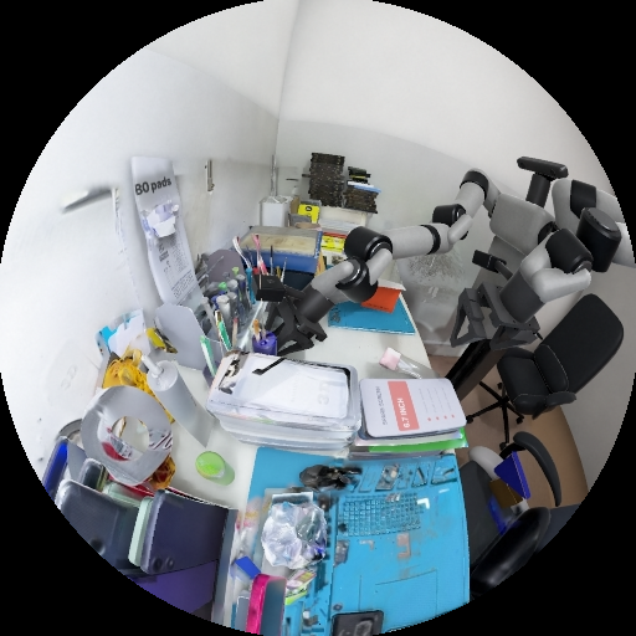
measured depth of the grey tape reel near (145,463) (cm) = 15
camera-nearest of the surface at (369,201) and the packet near (157,214) = packet near (157,214)
lens-to-white rectangular panel near (252,386) distance (cm) = 25
depth reading for the surface at (359,324) (cm) = 54
the surface at (360,316) camera range (cm) = 57
the surface at (338,425) distance from viewpoint (cm) = 23
camera-to-surface at (267,262) distance (cm) = 50
farther from camera (the surface at (162,195) vs the surface at (291,82)) = surface at (291,82)
